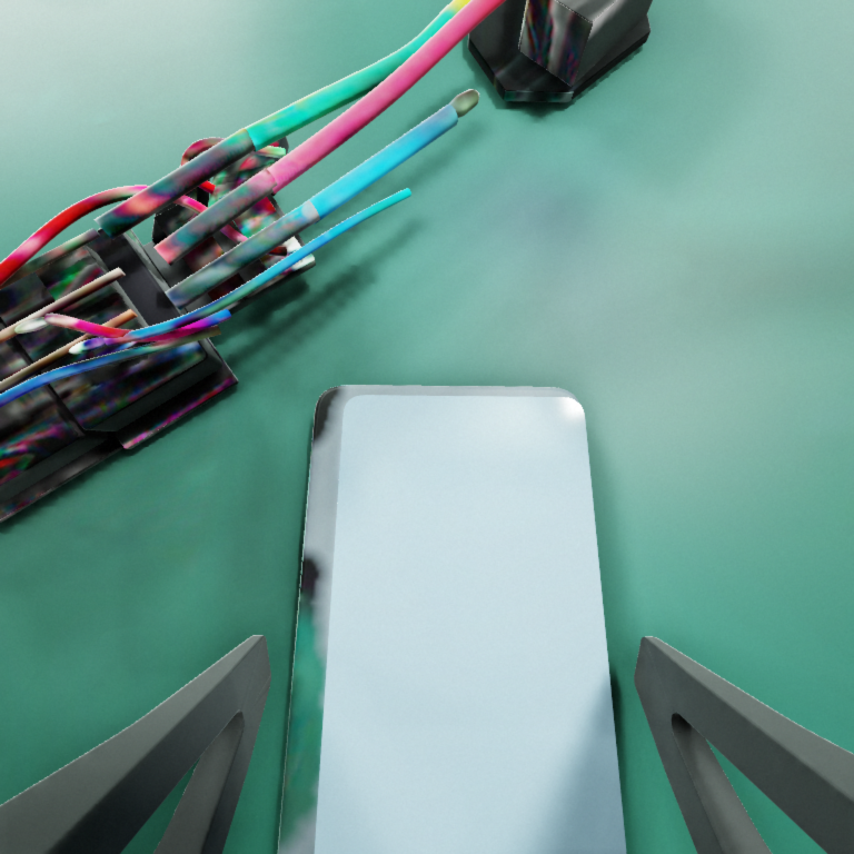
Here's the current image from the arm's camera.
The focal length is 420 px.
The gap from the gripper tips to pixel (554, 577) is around 32 mm.
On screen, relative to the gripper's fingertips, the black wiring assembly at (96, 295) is higher.
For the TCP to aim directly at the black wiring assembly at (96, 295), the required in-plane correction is 87 mm to the left and 82 mm up.
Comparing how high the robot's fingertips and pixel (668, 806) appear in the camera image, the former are higher.
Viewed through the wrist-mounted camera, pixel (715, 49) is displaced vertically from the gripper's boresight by 177 mm up.
